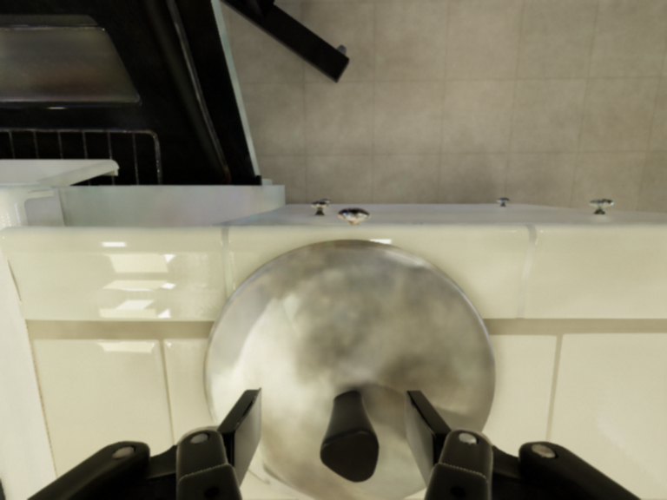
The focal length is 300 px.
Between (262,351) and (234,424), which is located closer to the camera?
(234,424)

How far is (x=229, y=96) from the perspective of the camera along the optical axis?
1.930 feet

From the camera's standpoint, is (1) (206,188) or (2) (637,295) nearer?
(2) (637,295)

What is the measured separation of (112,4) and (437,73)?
0.874 m

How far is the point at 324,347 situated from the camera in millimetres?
147

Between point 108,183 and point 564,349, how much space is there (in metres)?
0.874

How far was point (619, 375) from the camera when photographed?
16.7cm

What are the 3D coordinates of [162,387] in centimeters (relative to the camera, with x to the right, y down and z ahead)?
(-9.8, 7.9, 17.3)

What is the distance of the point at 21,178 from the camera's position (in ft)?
0.653

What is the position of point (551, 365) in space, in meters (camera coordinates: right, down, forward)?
(0.120, 0.064, 0.167)

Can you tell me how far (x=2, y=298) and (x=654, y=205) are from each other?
1569mm

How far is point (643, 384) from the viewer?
0.549ft

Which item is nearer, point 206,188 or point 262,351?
point 262,351

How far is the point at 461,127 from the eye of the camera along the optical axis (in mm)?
1003

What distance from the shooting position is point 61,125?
59.1 cm

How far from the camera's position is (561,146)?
1.008 metres

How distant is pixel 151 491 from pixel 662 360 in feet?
0.795

